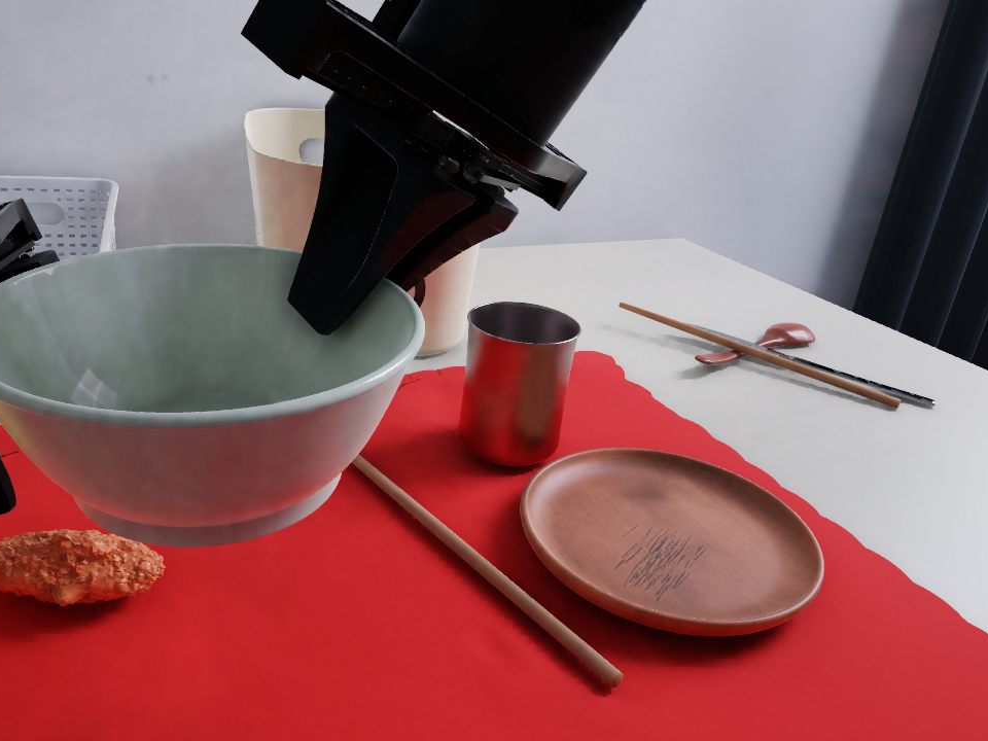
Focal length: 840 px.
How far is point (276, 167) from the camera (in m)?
0.56
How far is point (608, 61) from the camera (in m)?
0.91
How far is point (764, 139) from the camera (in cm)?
105.9
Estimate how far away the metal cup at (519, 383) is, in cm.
51.4
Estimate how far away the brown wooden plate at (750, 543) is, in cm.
40.4
